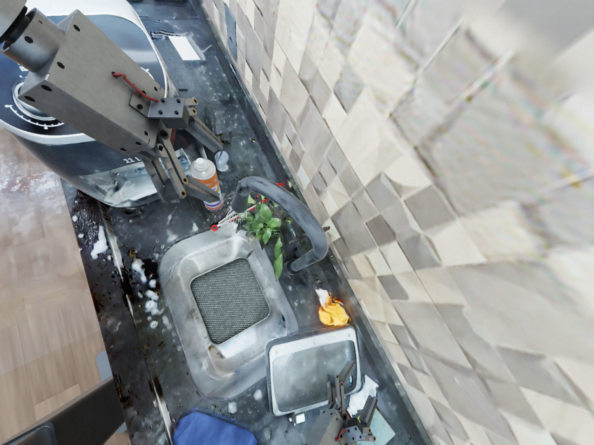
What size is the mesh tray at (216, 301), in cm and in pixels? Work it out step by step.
Physical span ≈ 25.6 cm
Edge pixels: (214, 268), (243, 332)
Span in the image = √((243 − 214)² + (332 − 268)²) = 70 px
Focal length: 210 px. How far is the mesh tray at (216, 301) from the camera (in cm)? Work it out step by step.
Distance = focal length × physical span ÷ span in the image = 210 × 25.6 ÷ 70 = 76.8 cm
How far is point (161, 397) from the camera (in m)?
0.503
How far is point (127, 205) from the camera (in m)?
0.583
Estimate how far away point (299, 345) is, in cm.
56.8
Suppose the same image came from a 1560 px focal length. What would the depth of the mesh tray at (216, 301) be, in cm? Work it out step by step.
Distance = focal length × physical span ÷ span in the image = 1560 × 25.6 ÷ 70 = 570.5 cm
